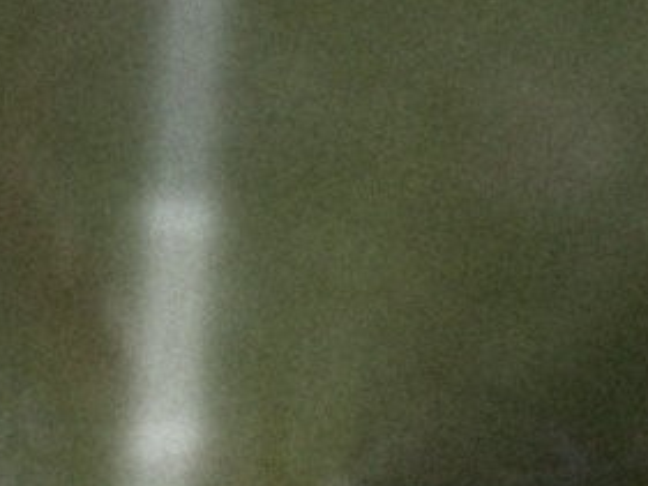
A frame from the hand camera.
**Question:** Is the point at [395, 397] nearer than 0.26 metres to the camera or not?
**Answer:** yes

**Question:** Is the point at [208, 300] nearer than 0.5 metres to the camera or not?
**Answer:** yes

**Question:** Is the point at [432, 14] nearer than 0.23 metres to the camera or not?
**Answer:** yes

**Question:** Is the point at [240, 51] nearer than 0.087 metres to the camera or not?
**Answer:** no

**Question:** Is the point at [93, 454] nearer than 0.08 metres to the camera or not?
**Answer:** no

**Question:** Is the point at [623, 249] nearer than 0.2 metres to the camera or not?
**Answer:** yes

